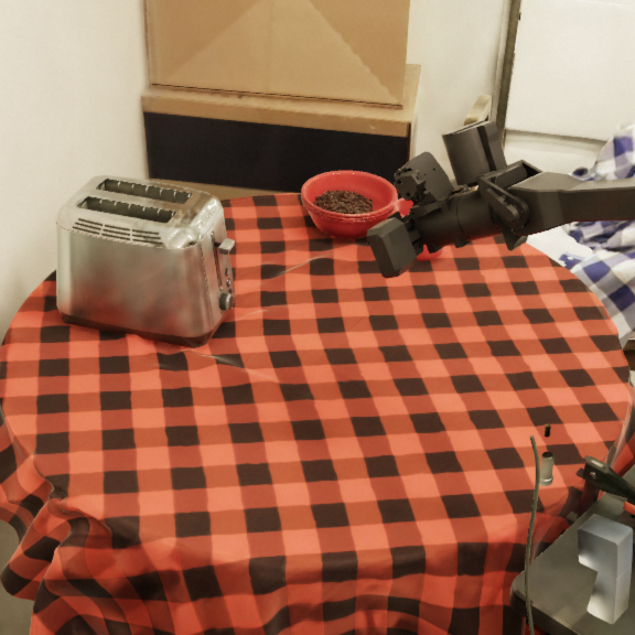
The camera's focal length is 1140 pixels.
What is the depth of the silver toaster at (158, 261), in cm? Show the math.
True size ≈ 25.0 cm
Endpoints: (56, 243), (232, 275)
Size in the image = √((232 - 56)² + (275 - 243)²) = 179 px
Depth = focal length × true size / size in the image = 1140 × 25.0 / 179 = 159.2 cm
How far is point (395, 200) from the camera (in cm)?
191.9
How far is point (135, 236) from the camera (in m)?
1.550
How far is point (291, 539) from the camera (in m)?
1.341
